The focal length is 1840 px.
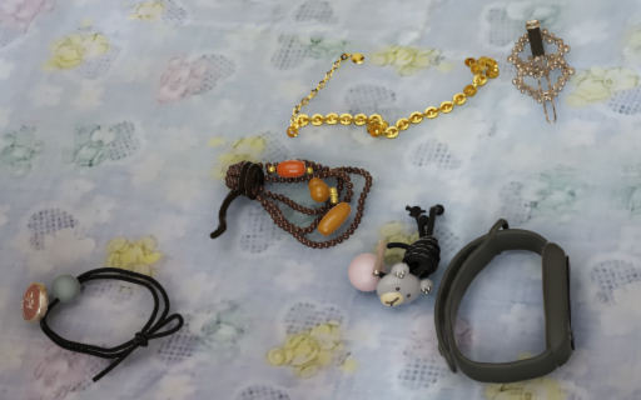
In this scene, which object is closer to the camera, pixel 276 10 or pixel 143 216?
pixel 143 216

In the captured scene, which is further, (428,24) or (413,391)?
(428,24)

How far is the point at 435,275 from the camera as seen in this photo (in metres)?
0.763

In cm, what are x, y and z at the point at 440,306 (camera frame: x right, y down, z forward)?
(4.8, 4.3, 73.8)

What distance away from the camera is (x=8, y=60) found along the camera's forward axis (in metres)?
0.890

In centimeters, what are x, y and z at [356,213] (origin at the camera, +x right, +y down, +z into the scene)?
(1.5, 0.6, 79.1)

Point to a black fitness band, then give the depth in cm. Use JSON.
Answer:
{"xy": [456, 291], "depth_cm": 74.2}

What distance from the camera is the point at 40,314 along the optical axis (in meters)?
0.783

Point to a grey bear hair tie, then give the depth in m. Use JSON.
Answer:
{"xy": [416, 261], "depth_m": 0.754}

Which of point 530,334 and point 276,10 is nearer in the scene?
point 530,334

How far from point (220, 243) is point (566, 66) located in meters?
0.171

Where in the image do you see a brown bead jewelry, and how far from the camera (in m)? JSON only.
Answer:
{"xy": [243, 180], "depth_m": 0.799}

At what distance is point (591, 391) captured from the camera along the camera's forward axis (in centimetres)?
71.5

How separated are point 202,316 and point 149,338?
0.089ft

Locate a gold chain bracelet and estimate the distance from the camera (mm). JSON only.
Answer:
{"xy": [471, 90], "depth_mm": 814}

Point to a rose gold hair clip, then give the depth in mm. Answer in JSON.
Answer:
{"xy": [530, 38], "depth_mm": 820}

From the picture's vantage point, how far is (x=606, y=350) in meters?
0.724

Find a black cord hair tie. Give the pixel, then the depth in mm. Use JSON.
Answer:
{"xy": [69, 286], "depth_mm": 787}

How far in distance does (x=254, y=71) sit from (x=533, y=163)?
0.145m

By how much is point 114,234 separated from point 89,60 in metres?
0.107

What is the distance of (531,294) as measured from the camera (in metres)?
0.747

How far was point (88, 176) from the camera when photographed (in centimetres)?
83.5

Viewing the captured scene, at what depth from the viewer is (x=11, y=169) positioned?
0.848 metres
